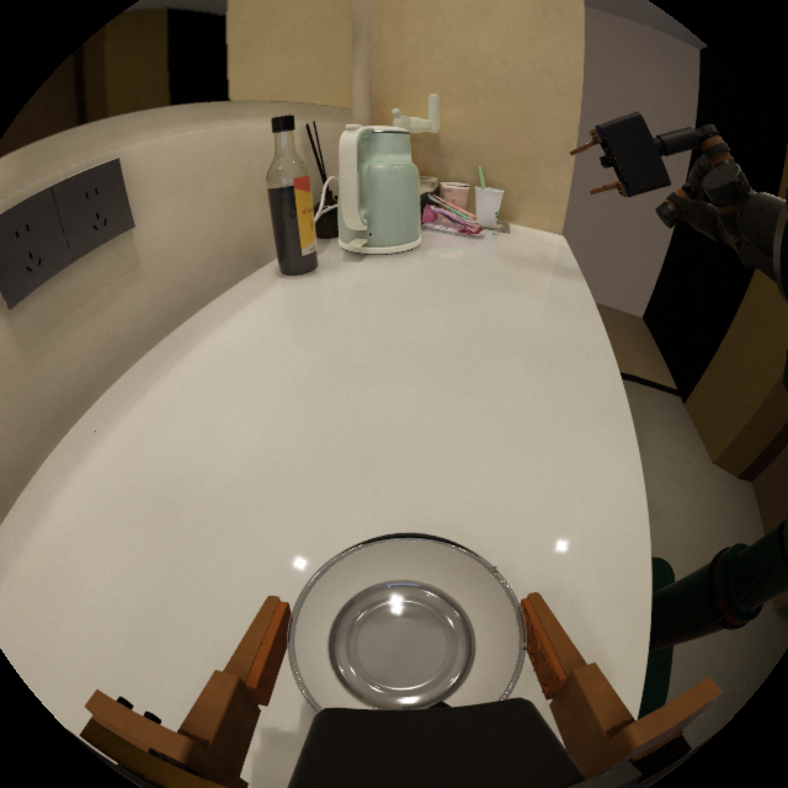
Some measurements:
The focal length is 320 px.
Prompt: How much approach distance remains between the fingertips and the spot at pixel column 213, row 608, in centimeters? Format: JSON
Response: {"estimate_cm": 4.7}

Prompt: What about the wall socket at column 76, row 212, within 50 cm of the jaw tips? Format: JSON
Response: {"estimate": true}

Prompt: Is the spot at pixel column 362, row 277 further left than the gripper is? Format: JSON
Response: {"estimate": true}

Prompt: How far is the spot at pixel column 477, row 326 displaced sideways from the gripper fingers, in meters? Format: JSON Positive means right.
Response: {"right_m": 0.091}

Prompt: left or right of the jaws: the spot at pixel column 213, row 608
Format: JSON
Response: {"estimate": "left"}

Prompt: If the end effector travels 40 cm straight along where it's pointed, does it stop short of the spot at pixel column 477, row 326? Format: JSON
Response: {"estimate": false}

